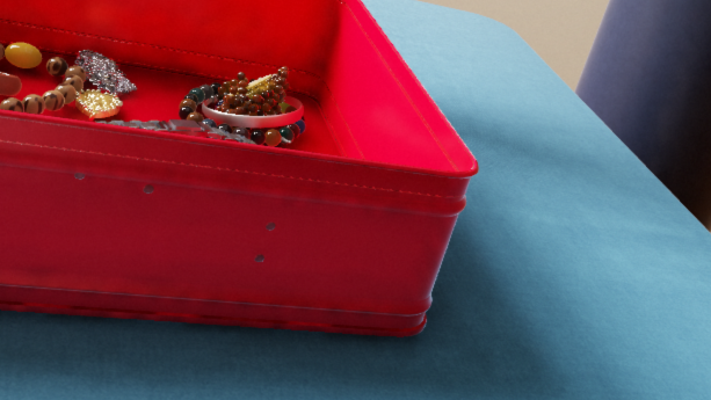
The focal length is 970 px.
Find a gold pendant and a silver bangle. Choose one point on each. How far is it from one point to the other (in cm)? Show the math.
Gold pendant: pixel (100, 109), depth ≈ 45.1 cm
Silver bangle: pixel (280, 118), depth ≈ 47.2 cm
Gap in the image plane ≈ 8.1 cm
Depth gap = 47.2 − 45.1 = 2.1 cm
Distance = √(gap in the image plane² + depth gap²) = √(8.1² + 2.1²) = 8.4 cm
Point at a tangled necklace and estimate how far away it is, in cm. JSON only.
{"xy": [101, 68], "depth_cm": 48.8}
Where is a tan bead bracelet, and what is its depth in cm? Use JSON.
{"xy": [73, 75], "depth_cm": 46.1}
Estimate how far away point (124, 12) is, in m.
0.508
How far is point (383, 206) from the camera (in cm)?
33.4
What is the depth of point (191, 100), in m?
0.480
